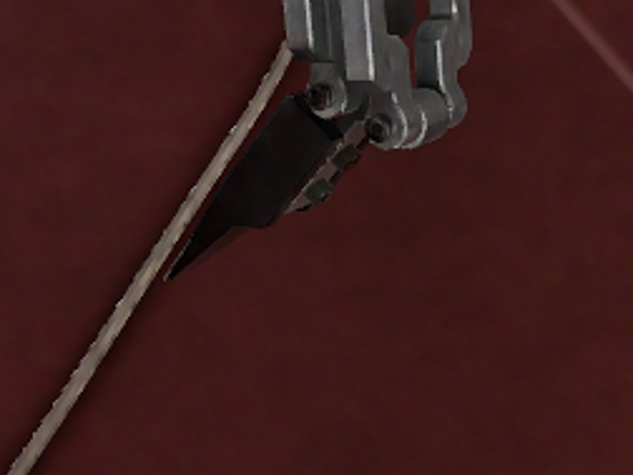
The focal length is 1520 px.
Point column 207, row 197 sits 65.8 centimeters from the camera.
Ranking point column 295, row 202 and point column 476, row 204 by depth, the farther comes out as point column 476, row 204.
Point column 94, row 26 sits 69.1 centimeters from the camera.
The distance from the camera to point column 563, row 473 is 62.4 centimeters.
The distance of point column 94, row 26 from point column 207, row 197 is about 10.2 centimeters.
The actual distance between point column 563, row 473 and point column 476, row 131 is close to 16.1 centimeters.
